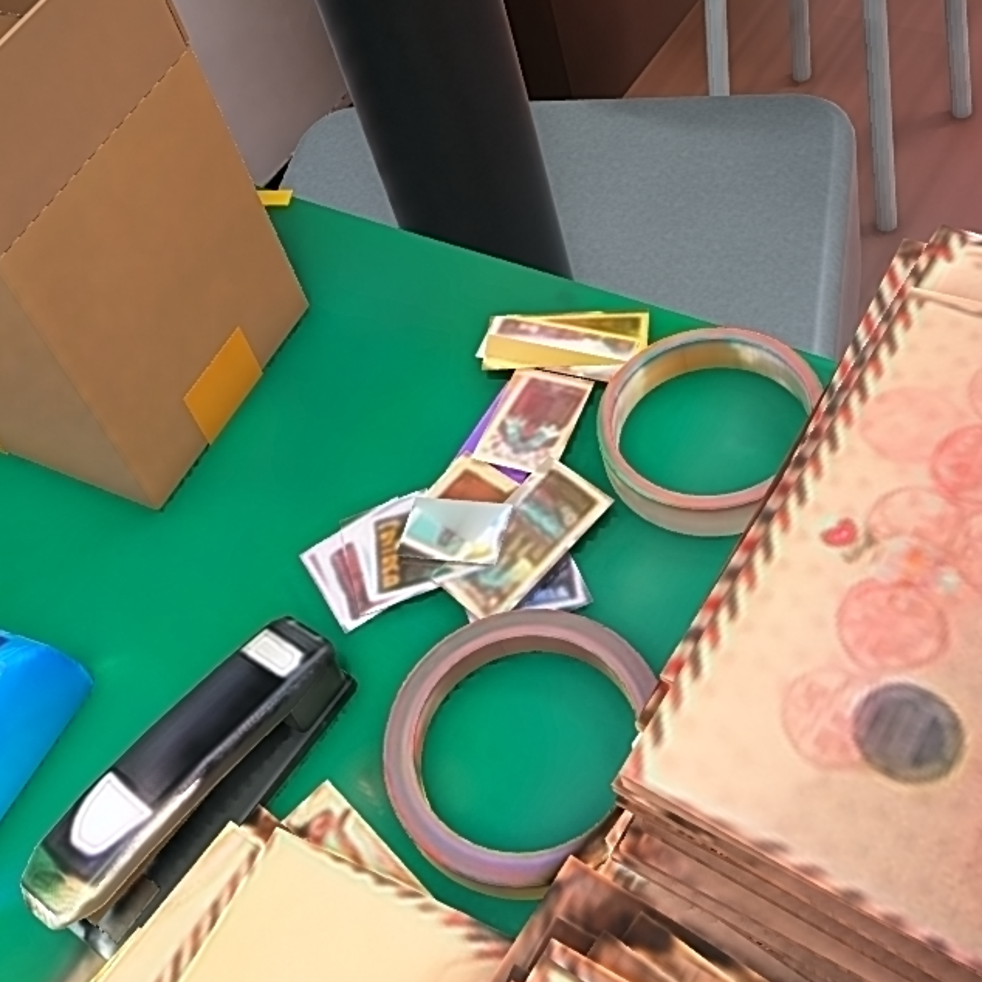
The real-world length of the black stapler comes to approximately 12.8 cm.
